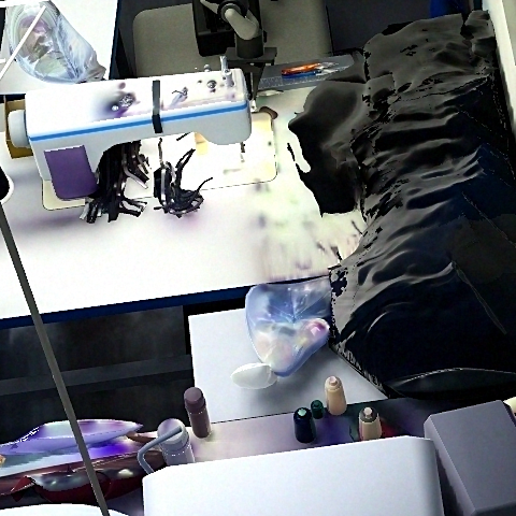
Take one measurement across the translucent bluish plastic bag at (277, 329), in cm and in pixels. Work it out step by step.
True span ≈ 16.0 cm
Edges: (247, 333), (332, 323)
Span in pixels = √((332 − 247)² + (333 − 323)²) = 86 px
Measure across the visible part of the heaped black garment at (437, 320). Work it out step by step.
True span ≈ 12.6 cm
Edges: (434, 282), (440, 351)
Span in pixels = √((440 − 434)² + (351 − 282)²) = 69 px
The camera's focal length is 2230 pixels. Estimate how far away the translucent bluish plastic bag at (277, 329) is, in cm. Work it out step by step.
Distance = focal length × true span ÷ span in pixels = 2230 × 16.0 ÷ 86 = 414.9 cm
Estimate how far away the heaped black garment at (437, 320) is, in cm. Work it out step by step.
Distance = focal length × true span ÷ span in pixels = 2230 × 12.6 ÷ 69 = 407.2 cm
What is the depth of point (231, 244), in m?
4.375
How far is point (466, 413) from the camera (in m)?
3.781
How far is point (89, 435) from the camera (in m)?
4.141
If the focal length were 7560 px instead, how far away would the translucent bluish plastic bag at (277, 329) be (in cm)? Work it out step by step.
Distance = focal length × true span ÷ span in pixels = 7560 × 16.0 ÷ 86 = 1406.5 cm
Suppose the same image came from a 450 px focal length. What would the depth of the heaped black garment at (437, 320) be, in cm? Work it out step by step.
Distance = focal length × true span ÷ span in pixels = 450 × 12.6 ÷ 69 = 82.2 cm
